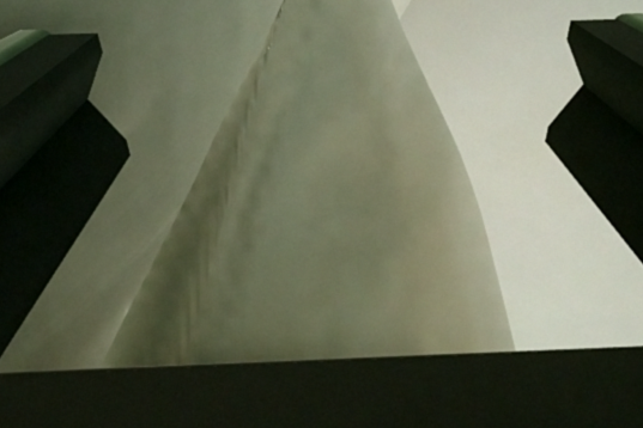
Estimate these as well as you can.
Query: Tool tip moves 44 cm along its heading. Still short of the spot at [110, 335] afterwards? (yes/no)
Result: no
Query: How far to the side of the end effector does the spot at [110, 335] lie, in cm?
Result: left 17.7 cm
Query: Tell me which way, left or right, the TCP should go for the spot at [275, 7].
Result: left
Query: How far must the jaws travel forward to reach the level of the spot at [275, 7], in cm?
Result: 11.6 cm
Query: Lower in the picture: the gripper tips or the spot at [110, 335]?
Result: the spot at [110, 335]
